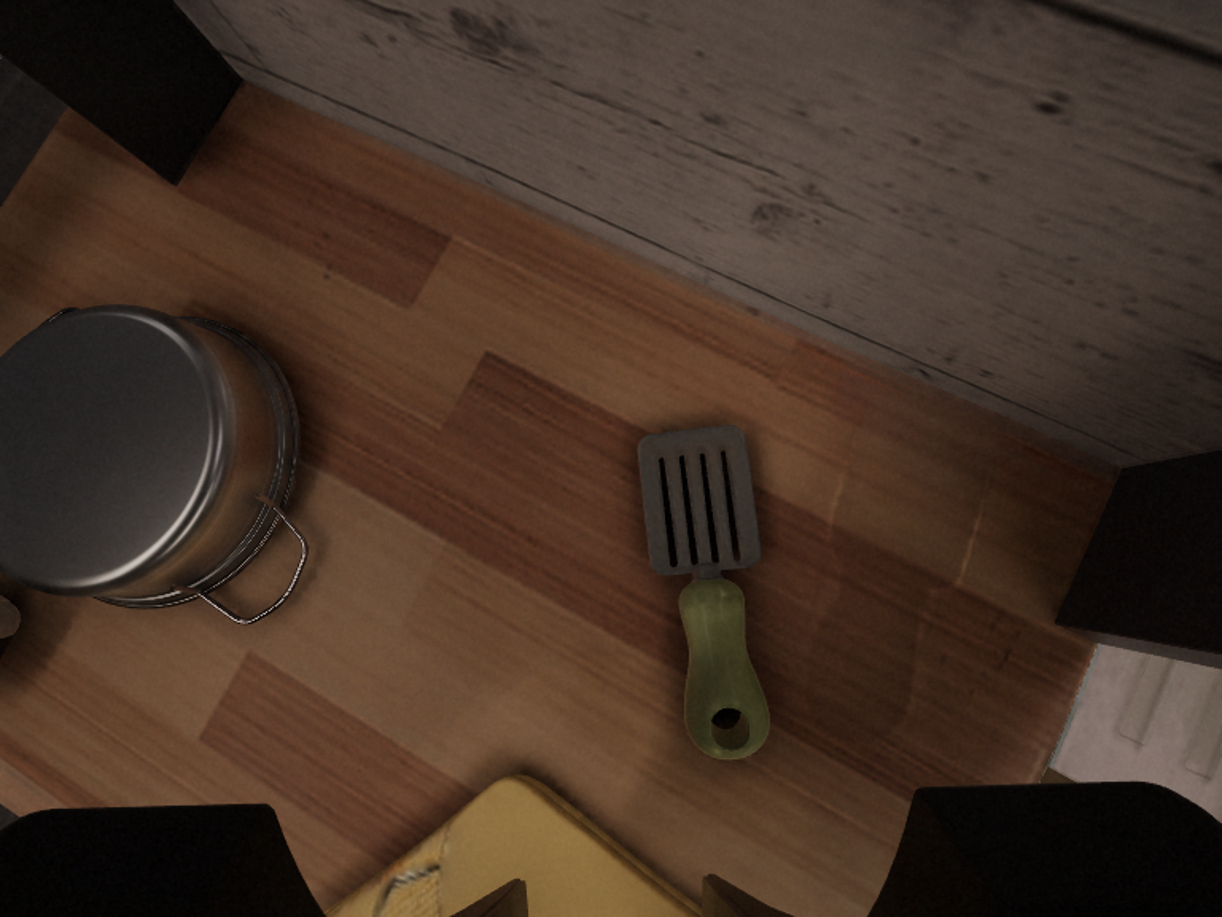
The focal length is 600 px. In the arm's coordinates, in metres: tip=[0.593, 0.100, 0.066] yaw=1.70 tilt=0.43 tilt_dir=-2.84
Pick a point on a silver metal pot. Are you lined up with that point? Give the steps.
Silver metal pot: pixel (140, 411)
Going straight down, the gripper lands at: (625, 817)
Error right in the picture ≈ -0.134 m
Error up in the picture ≈ 0.119 m
Picture right, in the arm's axes = (cos(yaw), sin(yaw)) = (cos(1.70), sin(1.70)) = (-0.129, 0.992)
Picture up, in the arm's axes = (-sin(yaw), cos(yaw)) = (-0.992, -0.129)
Move = error right × picture right + error up × picture up = -0.134 × (-0.129, 0.992) + 0.119 × (-0.992, -0.129) = (-0.101, -0.148) m
Goal = tip + move = (0.593, 0.100) + (-0.101, -0.148) = (0.492, -0.048) m
Length of the move = √((-0.101)² + (-0.148)²) = 0.179 m
Lined up (within 0.02 m)? 0.179 ≥ 0.02, so no
